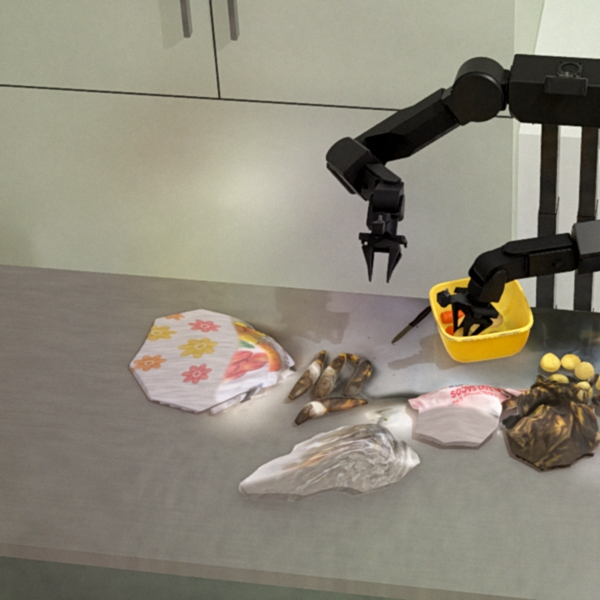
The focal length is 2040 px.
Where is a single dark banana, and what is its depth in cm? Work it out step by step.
Position in the image: (336, 404)
Opposite edges: (296, 415), (355, 397)
Apparent size = √((355 − 296)² + (415 − 397)²) = 62 px
Actual size ≈ 13.5 cm
Distance from the camera = focal length × actual size ÷ apparent size = 2040 × 13.5 ÷ 62 = 444.2 cm
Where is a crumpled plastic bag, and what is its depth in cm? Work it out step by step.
Position in the image: (307, 466)
Opposite edges: (239, 491), (408, 445)
Apparent size = √((408 − 239)² + (491 − 445)²) = 175 px
Actual size ≈ 37.1 cm
Distance from the camera = focal length × actual size ÷ apparent size = 2040 × 37.1 ÷ 175 = 432.5 cm
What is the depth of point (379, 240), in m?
4.472
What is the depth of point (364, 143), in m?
4.770
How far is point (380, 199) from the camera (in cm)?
449.4
